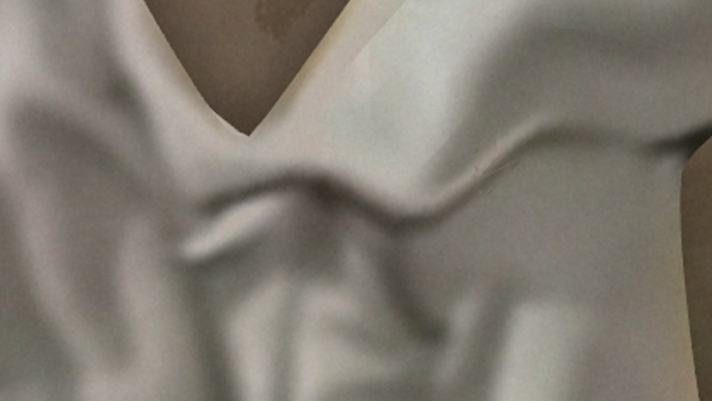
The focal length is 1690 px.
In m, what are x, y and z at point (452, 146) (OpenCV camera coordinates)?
(0.007, -0.004, 0.130)

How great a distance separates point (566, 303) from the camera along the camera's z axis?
14.6cm

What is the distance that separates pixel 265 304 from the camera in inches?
5.80

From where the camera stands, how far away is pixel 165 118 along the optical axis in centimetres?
13.8

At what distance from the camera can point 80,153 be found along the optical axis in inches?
5.52

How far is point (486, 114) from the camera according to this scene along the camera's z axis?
130mm

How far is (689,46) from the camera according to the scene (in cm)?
12.2

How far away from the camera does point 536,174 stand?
0.453 ft

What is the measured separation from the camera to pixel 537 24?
12.9cm

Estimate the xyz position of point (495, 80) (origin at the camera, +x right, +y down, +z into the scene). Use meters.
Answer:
(0.011, -0.009, 0.130)

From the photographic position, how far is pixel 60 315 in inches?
5.72

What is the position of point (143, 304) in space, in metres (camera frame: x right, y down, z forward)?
(-0.018, 0.009, 0.145)

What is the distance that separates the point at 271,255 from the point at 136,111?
0.02 m
